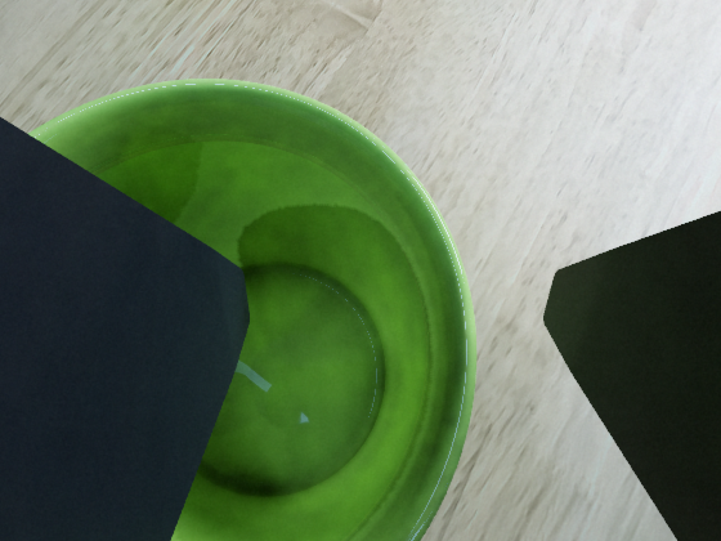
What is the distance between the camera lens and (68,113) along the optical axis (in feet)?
0.24

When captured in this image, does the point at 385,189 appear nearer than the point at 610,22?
Yes

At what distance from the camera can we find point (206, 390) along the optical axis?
65 mm

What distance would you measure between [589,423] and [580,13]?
170 millimetres

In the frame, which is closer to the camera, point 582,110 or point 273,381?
point 273,381

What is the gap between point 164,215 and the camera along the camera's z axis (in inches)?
4.16

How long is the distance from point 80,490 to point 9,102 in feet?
0.69

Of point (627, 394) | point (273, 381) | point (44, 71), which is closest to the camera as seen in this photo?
point (627, 394)

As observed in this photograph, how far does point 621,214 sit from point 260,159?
14.7 centimetres

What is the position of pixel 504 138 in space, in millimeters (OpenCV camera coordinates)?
(57, -53, 185)

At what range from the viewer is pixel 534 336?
164 mm

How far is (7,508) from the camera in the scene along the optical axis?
0.03m

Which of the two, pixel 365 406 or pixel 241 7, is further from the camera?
pixel 241 7

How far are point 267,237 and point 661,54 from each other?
186 mm

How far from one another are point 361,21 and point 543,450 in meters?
0.18

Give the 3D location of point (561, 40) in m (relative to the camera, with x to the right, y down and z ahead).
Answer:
(0.086, -0.098, 0.199)

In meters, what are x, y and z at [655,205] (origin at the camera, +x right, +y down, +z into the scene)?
(0.112, -0.025, 0.179)

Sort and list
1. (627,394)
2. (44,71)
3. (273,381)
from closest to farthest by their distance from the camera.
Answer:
(627,394) < (273,381) < (44,71)

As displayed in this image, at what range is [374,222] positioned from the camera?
0.09 metres

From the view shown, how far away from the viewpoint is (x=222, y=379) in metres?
0.07

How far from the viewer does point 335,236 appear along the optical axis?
0.11 metres

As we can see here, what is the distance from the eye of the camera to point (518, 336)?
0.538 feet

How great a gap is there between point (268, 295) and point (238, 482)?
0.06 m
